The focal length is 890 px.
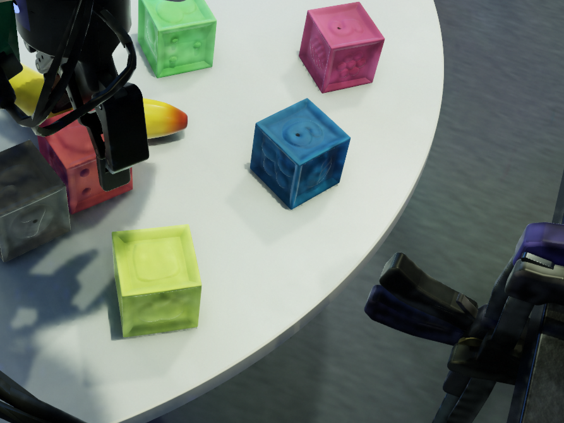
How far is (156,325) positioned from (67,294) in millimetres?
71

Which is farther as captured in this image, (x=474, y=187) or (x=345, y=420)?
(x=474, y=187)

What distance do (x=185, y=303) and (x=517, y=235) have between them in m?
1.216

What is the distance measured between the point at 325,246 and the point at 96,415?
0.219m

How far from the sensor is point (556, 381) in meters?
0.530

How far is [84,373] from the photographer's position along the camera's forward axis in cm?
60.6

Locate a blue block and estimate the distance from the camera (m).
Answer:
(311, 155), 0.686 m

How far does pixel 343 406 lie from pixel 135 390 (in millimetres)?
881

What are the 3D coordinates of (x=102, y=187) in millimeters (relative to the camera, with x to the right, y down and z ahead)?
(-129, -18, 645)

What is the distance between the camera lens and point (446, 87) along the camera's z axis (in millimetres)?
1966

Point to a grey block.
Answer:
[13, 175]

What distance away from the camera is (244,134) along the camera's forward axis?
0.766 m

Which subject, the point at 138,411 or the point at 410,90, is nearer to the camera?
the point at 138,411

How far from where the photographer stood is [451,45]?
2063 mm

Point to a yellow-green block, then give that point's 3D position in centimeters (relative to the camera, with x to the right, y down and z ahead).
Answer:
(160,264), at (-8.3, 3.6, 60.9)

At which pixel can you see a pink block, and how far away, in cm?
[350,52], 79.0 cm

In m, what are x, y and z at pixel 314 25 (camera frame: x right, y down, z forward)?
(0.029, -0.167, 0.800)

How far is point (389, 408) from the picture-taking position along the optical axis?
1446 millimetres

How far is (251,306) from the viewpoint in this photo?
65.6 centimetres

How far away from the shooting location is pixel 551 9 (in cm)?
220.2

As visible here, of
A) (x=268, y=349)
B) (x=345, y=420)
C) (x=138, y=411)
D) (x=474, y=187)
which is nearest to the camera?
(x=138, y=411)
